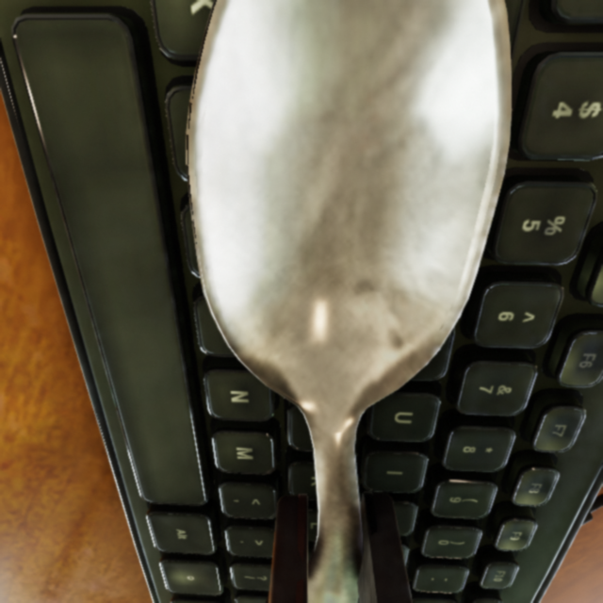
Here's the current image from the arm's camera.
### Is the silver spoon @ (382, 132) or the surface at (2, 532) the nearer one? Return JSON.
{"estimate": "silver spoon @ (382, 132)"}

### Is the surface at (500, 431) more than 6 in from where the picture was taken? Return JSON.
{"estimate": false}

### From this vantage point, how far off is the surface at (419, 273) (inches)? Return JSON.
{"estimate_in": 2.6}

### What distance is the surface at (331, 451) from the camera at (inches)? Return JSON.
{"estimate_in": 3.0}

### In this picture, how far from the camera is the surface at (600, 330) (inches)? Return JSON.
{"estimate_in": 3.4}

